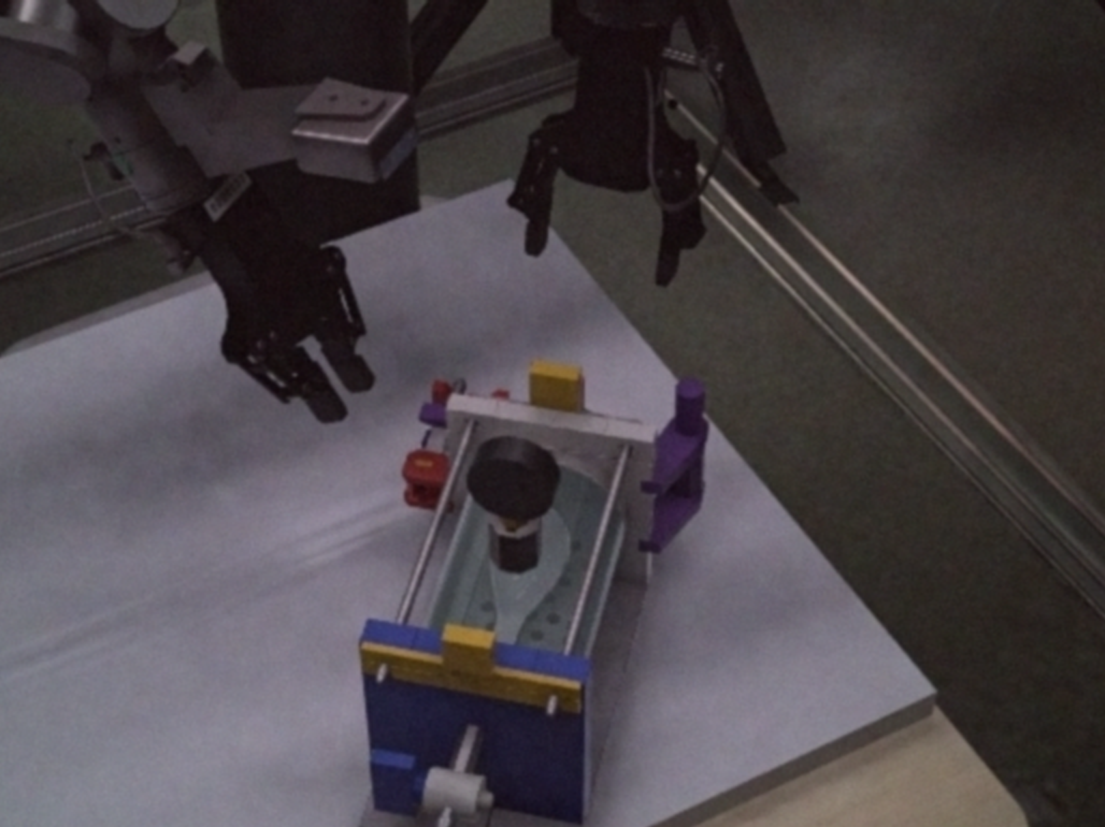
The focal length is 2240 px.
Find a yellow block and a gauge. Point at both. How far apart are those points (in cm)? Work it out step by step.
Yellow block: pixel (542, 379), depth ~ 117.4 cm
Gauge: pixel (534, 475), depth ~ 108.8 cm
Difference in the image plane ~ 4.9 cm
Depth difference = 117.4 - 108.8 = 8.6 cm
Straight-line distance = sqrt(difference in the image plane**2 + depth difference**2) = sqrt(4.9**2 + 8.6**2) = 9.9 cm
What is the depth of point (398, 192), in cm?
158.7
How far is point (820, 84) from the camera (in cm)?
258.8
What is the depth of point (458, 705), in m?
1.098
